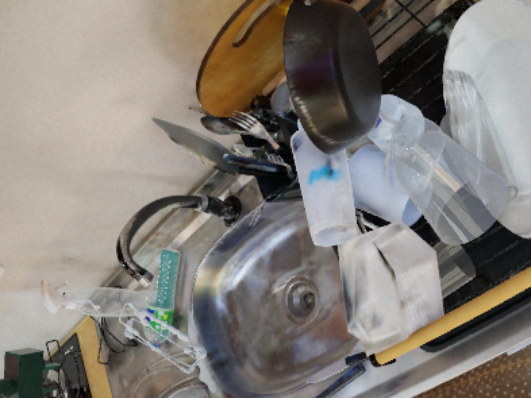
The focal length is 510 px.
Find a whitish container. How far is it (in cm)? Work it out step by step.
Location: (395, 288)
Edges: (382, 226), (399, 342)
Apparent size = √((399 - 382)² + (342 - 226)²) = 117 px
Physical size ≈ 12.8 cm
Distance = focal length · physical size / apparent size = 510 · 12.8 / 117 = 55.8 cm
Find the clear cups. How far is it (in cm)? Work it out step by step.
Location: (446, 203)
Edges: (389, 142), (491, 225)
Apparent size = √((491 - 389)² + (225 - 142)²) = 132 px
Physical size ≈ 14.5 cm
Distance = focal length · physical size / apparent size = 510 · 14.5 / 132 = 56.0 cm
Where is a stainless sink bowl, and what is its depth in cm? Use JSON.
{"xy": [227, 236], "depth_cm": 96.5}
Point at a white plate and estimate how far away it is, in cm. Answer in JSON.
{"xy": [526, 112], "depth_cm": 47.6}
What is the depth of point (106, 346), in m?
1.234
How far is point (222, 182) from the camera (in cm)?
96.0
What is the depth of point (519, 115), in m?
0.488
